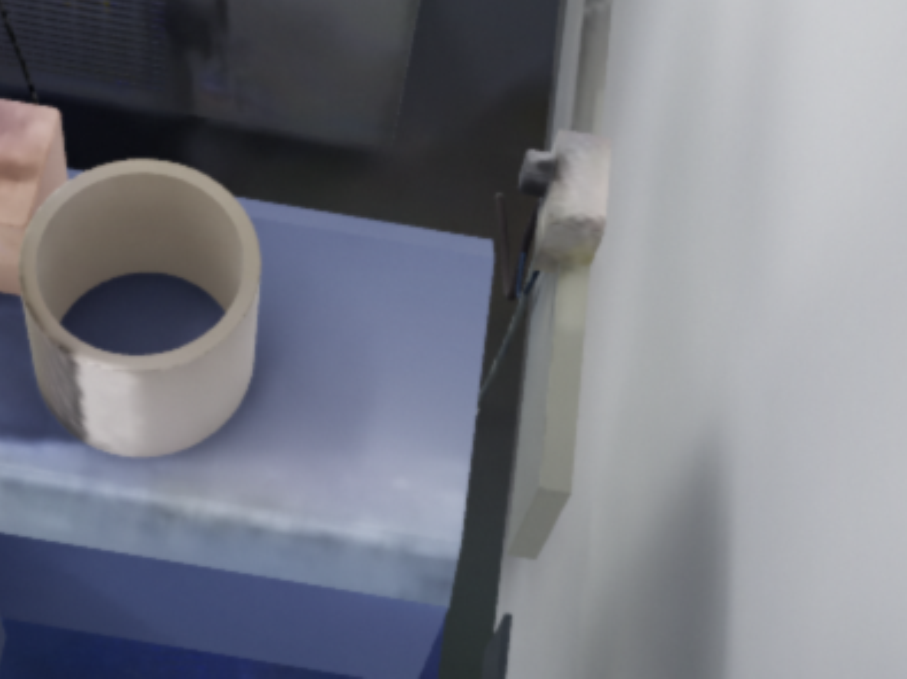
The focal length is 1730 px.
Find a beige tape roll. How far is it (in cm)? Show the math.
Location: (194, 377)
Opposite edges: (140, 158), (140, 456)
Apparent span = 456 - 158 = 298 px
Real span: about 11.2 cm
Distance = focal length * real span / apparent span = 1730 * 11.2 / 298 = 65.0 cm
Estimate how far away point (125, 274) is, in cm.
68.8
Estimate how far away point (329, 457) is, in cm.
65.7
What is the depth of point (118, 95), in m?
1.983
